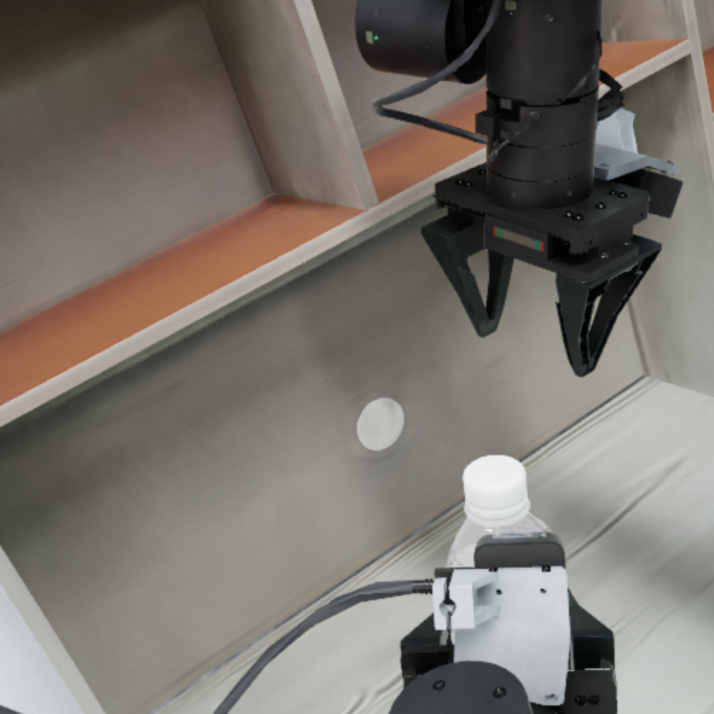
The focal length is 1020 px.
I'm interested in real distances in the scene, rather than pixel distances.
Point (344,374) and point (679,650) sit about 13 inches from each other.
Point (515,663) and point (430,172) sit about 14 inches from each other.
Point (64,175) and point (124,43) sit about 4 inches from each other.
